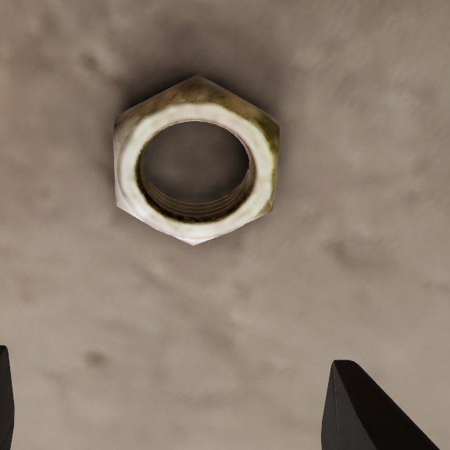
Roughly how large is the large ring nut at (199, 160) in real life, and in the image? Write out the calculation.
Physical span ≈ 3.5 cm
Opposite edges: (114, 160), (277, 160)
Span in the image = 277 - 114 = 163 px
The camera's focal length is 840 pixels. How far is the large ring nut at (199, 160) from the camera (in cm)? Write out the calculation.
Depth = focal length × physical span / span in the image = 840 × 3.5 / 163 = 18.0 cm
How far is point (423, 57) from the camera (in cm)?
17.3
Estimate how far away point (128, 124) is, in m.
0.176
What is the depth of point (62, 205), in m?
0.199
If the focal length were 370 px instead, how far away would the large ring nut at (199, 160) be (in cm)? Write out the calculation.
Depth = focal length × physical span / span in the image = 370 × 3.5 / 163 = 7.9 cm
